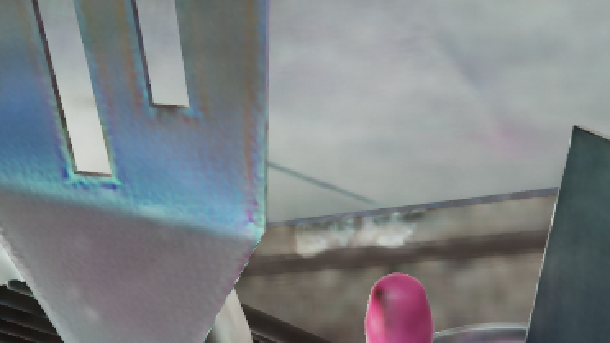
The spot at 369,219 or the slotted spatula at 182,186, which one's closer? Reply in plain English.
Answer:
Comparing the slotted spatula at 182,186 with the spot at 369,219, the nearer to the camera is the slotted spatula at 182,186.
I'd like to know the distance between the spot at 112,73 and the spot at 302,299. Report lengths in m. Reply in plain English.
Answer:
The Euclidean distance from the spot at 112,73 to the spot at 302,299 measures 0.172 m.
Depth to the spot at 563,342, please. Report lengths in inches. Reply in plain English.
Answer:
From the lens, the spot at 563,342 is about 4.8 in away.
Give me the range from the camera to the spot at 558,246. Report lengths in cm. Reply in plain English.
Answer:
The spot at 558,246 sits 11.6 cm from the camera.
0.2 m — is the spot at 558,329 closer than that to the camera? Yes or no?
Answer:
Yes
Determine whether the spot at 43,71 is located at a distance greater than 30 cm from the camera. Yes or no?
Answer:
No
